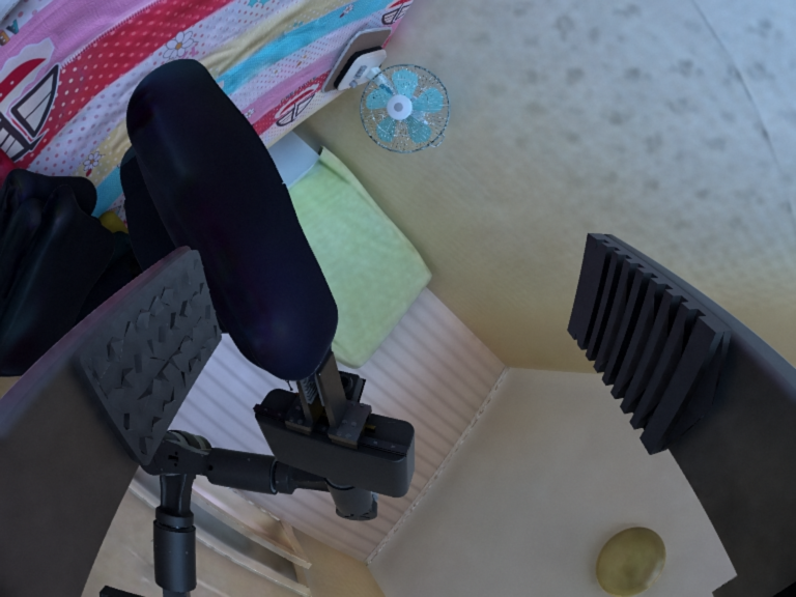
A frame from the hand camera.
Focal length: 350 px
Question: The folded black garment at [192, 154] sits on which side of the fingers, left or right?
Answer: left

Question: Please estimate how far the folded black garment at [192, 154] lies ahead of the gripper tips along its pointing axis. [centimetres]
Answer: 11.0 centimetres

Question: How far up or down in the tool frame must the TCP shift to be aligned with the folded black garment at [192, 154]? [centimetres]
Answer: 2.6 centimetres up

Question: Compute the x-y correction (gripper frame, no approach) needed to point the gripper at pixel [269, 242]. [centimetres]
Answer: 7.1 centimetres left, 3.0 centimetres down

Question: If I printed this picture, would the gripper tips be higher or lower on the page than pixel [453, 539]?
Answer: higher

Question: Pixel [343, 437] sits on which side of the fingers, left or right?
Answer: left

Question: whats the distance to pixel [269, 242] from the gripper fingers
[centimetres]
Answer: 14.6 centimetres

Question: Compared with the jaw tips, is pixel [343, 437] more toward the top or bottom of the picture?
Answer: bottom

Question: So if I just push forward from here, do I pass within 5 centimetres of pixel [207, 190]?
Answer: no

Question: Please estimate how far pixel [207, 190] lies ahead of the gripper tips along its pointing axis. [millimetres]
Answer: 105 millimetres

